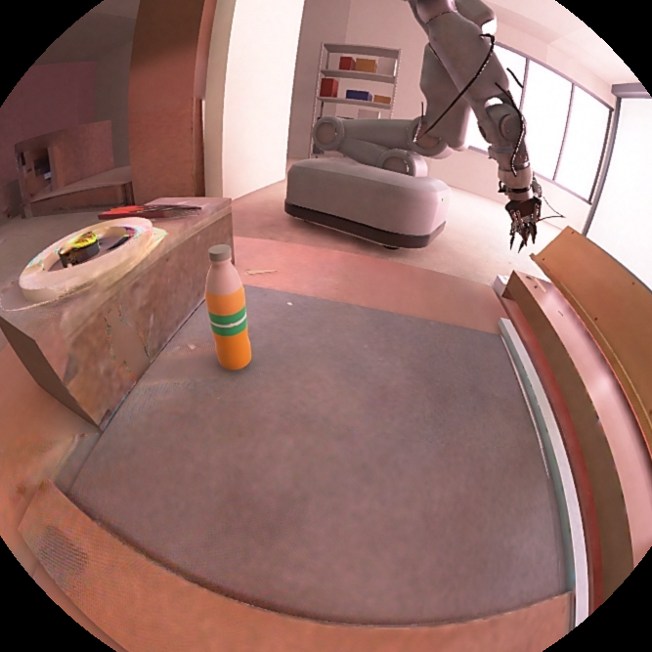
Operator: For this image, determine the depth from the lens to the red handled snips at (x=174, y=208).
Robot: 44.7cm
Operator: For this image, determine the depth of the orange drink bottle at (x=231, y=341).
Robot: 36.6cm
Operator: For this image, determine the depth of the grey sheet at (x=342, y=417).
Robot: 36.4cm
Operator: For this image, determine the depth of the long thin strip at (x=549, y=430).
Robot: 32.9cm
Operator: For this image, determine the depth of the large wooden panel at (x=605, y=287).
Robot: 43.8cm
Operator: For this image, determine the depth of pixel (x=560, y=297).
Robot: 60.4cm
